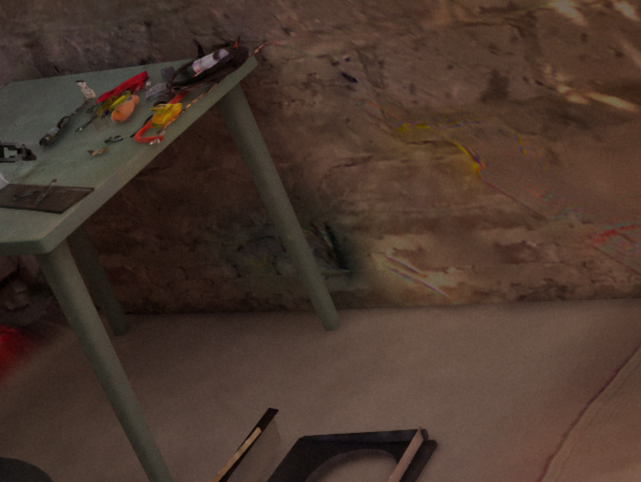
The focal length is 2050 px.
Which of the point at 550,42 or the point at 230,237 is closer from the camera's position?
the point at 550,42

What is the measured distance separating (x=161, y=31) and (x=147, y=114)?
341mm

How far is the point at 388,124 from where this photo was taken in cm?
457.3

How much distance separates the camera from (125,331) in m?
5.298

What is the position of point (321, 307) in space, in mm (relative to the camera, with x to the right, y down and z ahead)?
(2, 157, 4848)

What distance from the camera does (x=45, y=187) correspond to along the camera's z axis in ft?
14.150

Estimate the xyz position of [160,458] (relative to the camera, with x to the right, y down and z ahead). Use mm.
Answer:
(-342, 462, 4368)

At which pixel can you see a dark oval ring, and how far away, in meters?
(222, 70), 4.479 meters

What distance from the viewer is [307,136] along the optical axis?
4718 millimetres

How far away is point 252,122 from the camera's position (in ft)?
15.297

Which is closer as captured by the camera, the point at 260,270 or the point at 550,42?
the point at 550,42

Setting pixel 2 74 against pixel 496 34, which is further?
pixel 2 74

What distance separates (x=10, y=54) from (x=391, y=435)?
59.08 inches

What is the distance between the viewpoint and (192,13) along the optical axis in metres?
4.692

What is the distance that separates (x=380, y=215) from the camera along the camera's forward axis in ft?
15.549

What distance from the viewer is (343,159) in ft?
15.419

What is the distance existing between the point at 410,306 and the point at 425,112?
0.560m

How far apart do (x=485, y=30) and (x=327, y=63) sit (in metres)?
0.429
